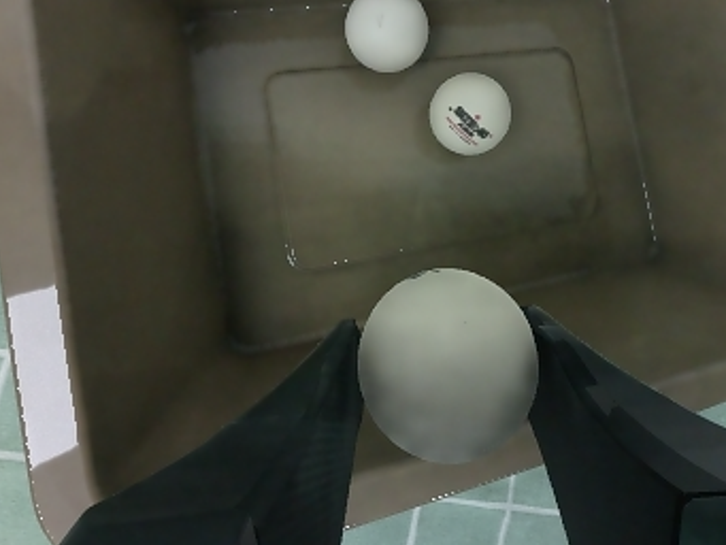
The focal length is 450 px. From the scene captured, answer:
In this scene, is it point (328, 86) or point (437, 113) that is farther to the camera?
point (328, 86)

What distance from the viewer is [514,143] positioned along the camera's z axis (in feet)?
0.754

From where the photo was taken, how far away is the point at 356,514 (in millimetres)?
151

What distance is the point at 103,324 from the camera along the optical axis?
148mm

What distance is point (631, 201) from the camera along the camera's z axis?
24.2cm

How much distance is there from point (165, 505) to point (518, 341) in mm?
62

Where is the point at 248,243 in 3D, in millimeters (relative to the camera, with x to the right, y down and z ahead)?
(-52, -18, 225)

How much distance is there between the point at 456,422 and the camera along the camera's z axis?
88mm

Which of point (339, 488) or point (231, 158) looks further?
point (231, 158)

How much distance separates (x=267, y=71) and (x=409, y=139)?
0.259 ft

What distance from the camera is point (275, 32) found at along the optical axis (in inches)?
8.36

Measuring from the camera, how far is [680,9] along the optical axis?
0.190 metres

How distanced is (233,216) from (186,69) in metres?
0.073

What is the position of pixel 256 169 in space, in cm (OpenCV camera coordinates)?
(-4.9, -5.4, 22.0)

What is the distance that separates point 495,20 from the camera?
22.1 centimetres

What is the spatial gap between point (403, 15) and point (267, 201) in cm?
10.8

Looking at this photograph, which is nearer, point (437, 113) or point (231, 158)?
point (437, 113)
